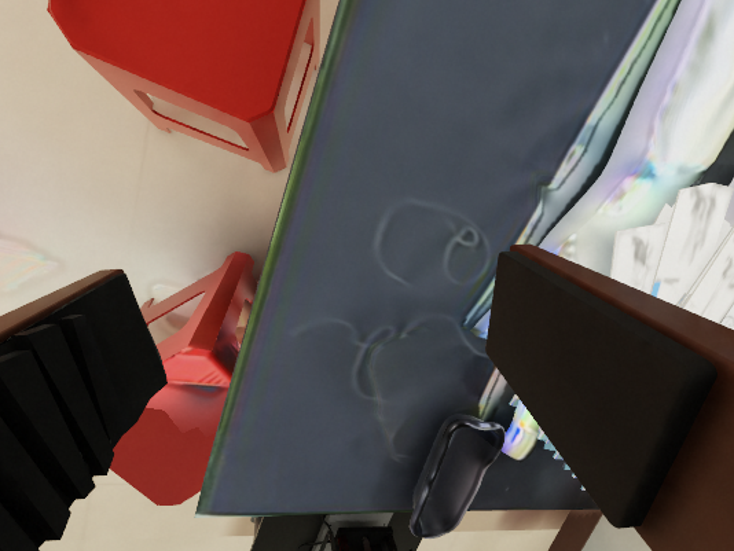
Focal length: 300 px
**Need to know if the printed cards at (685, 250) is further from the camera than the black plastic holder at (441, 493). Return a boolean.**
false

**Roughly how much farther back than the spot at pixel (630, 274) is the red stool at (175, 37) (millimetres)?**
134 mm

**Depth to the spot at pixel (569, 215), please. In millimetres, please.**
220 mm

